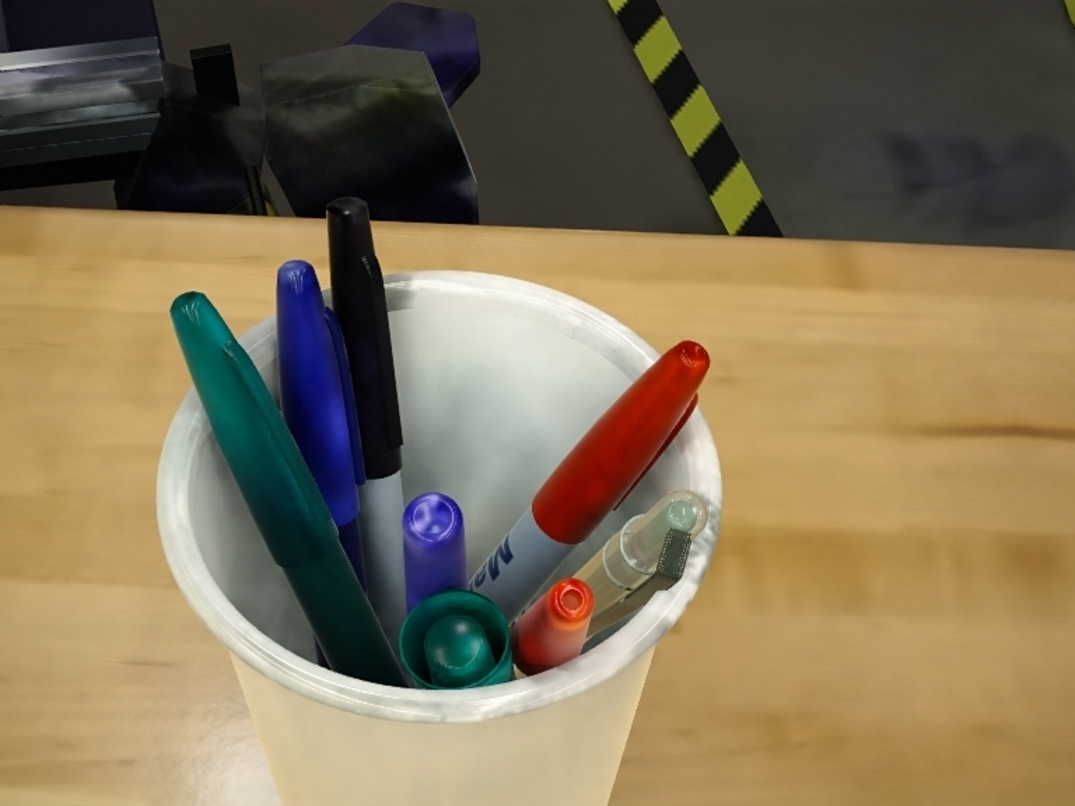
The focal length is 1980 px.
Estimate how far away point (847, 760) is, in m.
0.441
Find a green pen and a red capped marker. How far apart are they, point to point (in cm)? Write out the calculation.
Green pen: at (333, 617), depth ≈ 34.6 cm
Red capped marker: at (507, 578), depth ≈ 36.0 cm
Offset across the image ≈ 3.1 cm
Depth offset = 36.0 - 34.6 = 1.4 cm
Straight-line distance = sqrt(offset across the image^2 + depth offset^2) = sqrt(3.1^2 + 1.4^2) = 3.4 cm
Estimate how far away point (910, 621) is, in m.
0.465
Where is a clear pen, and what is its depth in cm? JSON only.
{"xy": [619, 574], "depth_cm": 32.2}
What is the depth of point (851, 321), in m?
0.526
